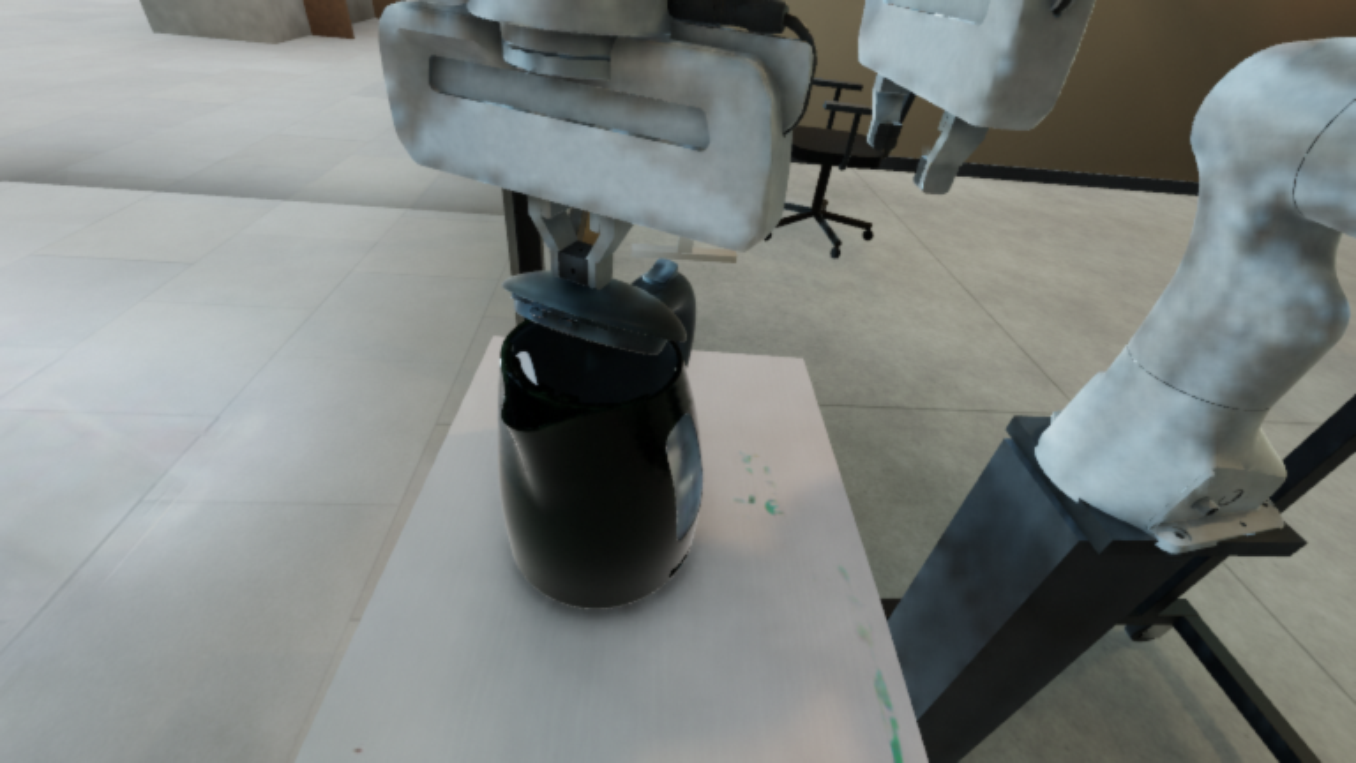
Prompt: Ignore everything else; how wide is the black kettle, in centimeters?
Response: Looks like 13 cm.

